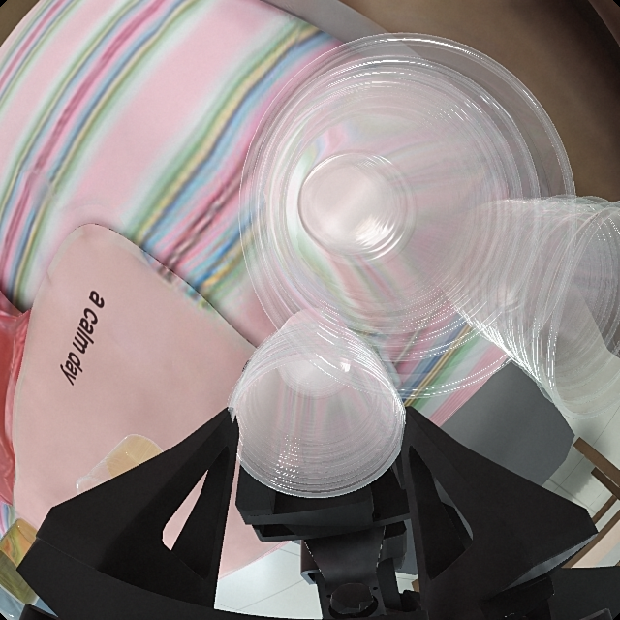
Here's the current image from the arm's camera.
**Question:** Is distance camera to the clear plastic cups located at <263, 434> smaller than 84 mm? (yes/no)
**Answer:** No

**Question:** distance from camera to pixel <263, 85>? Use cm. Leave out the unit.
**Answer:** 16.9

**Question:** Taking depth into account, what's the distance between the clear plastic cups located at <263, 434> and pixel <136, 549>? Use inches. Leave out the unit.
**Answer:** 3.6

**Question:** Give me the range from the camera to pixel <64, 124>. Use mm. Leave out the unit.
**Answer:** 152

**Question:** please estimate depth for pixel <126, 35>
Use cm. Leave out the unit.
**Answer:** 14.1

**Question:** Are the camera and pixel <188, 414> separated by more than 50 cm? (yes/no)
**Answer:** No

